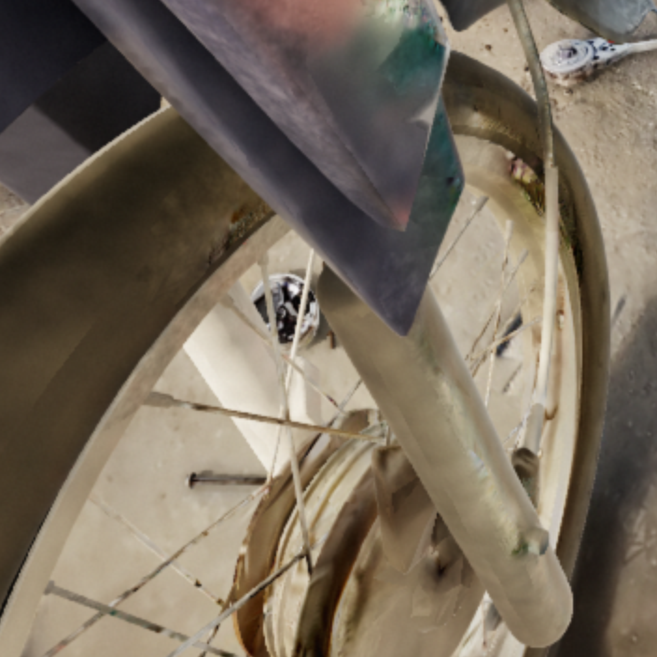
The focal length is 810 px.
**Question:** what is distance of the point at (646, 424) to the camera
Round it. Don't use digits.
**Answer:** Sixty-six centimetres.

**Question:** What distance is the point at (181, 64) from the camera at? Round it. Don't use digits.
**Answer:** Sixteen centimetres.

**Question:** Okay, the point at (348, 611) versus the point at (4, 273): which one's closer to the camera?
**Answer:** The point at (4, 273).

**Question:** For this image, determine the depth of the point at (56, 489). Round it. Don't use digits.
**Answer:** Twenty-six centimetres.

